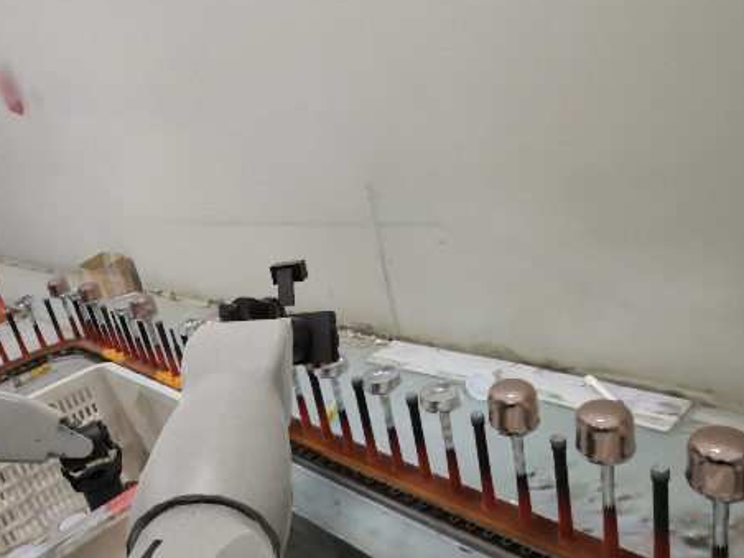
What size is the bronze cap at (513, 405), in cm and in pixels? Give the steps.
Actual size ≈ 5.7 cm
Endpoints: (513, 378), (513, 432)
Apparent size = 432 - 378 = 54 px
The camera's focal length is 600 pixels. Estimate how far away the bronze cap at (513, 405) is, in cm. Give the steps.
Depth = focal length × actual size / apparent size = 600 × 5.7 / 54 = 63.3 cm
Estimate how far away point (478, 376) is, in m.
1.052
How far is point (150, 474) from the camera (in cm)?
38.2
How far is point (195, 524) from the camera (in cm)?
33.1
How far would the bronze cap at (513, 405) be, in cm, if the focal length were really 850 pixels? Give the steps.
Depth = focal length × actual size / apparent size = 850 × 5.7 / 54 = 89.7 cm
